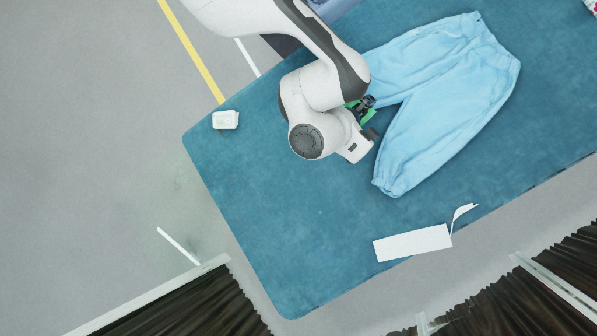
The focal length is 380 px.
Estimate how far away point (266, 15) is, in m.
0.57
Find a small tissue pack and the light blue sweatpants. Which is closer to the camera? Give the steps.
Small tissue pack: at (218, 121), depth ≈ 119.5 cm
Light blue sweatpants: at (461, 59), depth ≈ 100.3 cm
Comparison: 100.3 < 119.5
Closer: light blue sweatpants
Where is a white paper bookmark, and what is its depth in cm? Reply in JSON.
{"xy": [426, 242], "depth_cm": 105.4}
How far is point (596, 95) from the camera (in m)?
0.96
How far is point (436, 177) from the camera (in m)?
1.05
